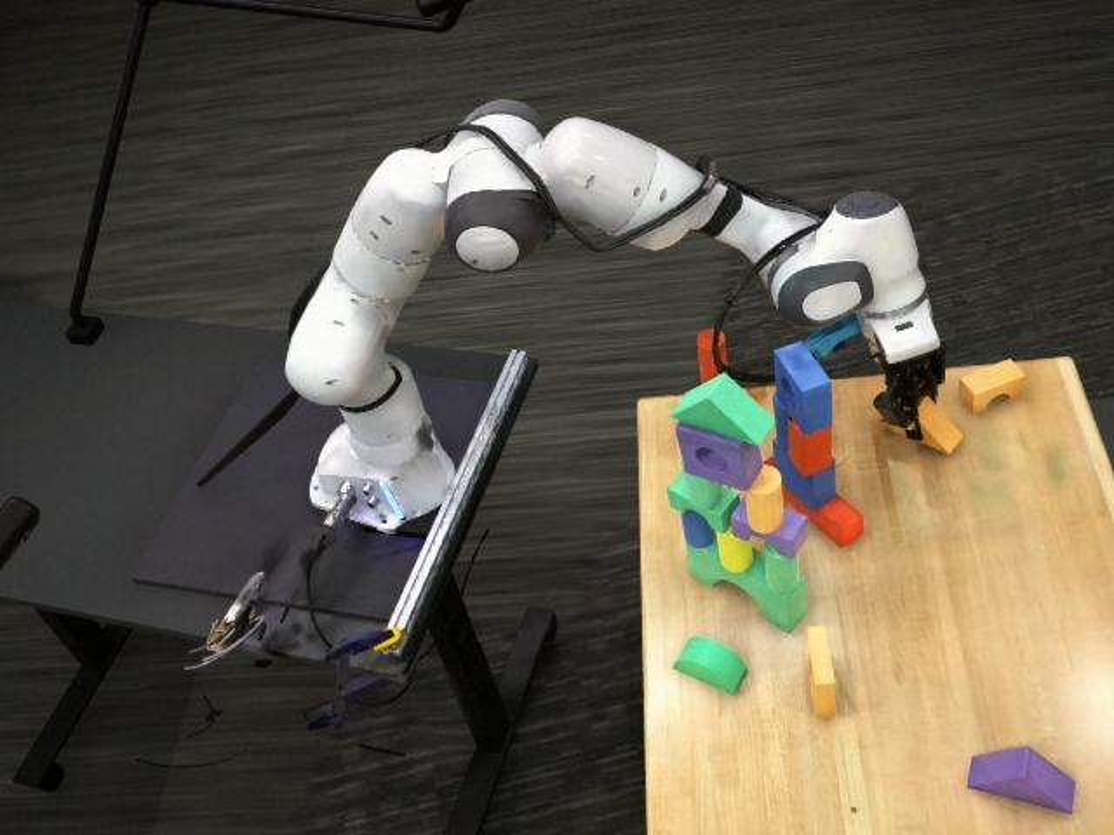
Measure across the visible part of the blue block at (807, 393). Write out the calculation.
Real span ~ 10.6 cm
Edges: (778, 349), (829, 426)
Apparent span = sqrt((829 - 778)**2 + (426 - 349)**2) = 92 px
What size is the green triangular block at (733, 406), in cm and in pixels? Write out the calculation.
Real span ~ 9.7 cm
Edges: (687, 391), (776, 421)
Apparent span = sqrt((776 - 687)**2 + (421 - 391)**2) = 94 px
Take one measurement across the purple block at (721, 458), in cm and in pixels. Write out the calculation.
Real span ~ 9.1 cm
Edges: (678, 445), (760, 471)
Apparent span = sqrt((760 - 678)**2 + (471 - 445)**2) = 86 px
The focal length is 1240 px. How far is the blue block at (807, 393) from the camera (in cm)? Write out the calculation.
Depth = focal length * real span / apparent span = 1240 * 10.6 / 92 = 142.9 cm
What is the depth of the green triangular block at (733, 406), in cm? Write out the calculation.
Depth = focal length * real span / apparent span = 1240 * 9.7 / 94 = 128.0 cm
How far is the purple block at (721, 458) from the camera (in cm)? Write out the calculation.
Depth = focal length * real span / apparent span = 1240 * 9.1 / 86 = 131.2 cm
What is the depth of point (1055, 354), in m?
2.978
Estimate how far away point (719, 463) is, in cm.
130.2
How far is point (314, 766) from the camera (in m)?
2.560
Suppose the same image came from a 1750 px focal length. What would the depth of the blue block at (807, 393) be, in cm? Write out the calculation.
Depth = focal length * real span / apparent span = 1750 * 10.6 / 92 = 201.6 cm
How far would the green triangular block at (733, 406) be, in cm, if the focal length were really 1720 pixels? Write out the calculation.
Depth = focal length * real span / apparent span = 1720 * 9.7 / 94 = 177.5 cm
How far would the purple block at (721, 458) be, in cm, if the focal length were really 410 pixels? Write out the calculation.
Depth = focal length * real span / apparent span = 410 * 9.1 / 86 = 43.4 cm
